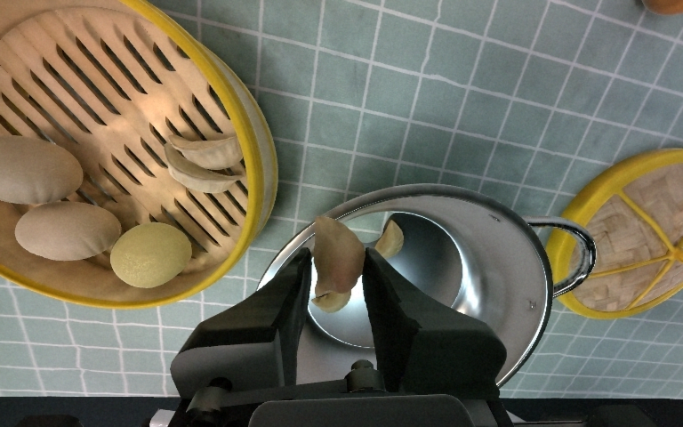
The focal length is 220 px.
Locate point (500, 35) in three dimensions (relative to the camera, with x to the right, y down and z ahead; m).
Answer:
(0.141, -0.159, 0.193)

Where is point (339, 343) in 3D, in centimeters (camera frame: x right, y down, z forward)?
(-0.3, 17.2, 28.6)

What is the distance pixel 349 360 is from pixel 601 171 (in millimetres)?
372

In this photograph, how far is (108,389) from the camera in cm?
28.2

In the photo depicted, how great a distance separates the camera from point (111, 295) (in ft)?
0.592

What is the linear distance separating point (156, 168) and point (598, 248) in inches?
18.03

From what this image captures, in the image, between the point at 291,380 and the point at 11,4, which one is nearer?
the point at 291,380

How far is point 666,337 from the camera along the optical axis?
13.39 inches

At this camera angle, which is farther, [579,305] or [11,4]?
[579,305]

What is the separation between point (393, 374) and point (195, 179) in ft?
0.560

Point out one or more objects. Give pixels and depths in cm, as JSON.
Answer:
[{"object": "dumpling", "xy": [333, 249], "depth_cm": 10.4}, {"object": "yellow bun", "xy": [143, 252], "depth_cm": 16.3}]

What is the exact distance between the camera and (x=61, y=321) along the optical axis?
0.806 feet

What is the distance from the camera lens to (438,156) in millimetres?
222

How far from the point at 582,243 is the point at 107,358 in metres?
0.513

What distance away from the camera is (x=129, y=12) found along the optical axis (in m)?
0.144

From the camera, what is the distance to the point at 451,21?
18.7 cm

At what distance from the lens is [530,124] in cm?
21.9

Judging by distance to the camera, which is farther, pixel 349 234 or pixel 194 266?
pixel 194 266
